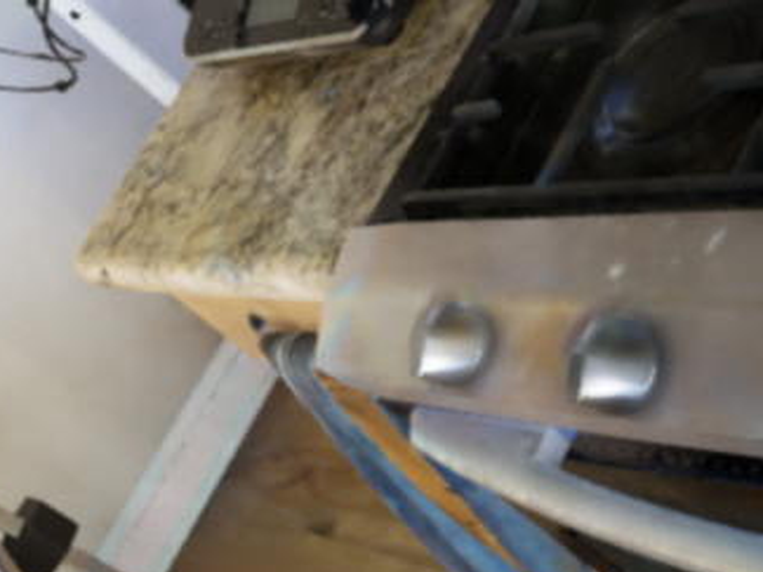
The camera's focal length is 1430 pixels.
Tell me if the stove knob seen at [622, 387] is wider than 2 centimeters. -> yes
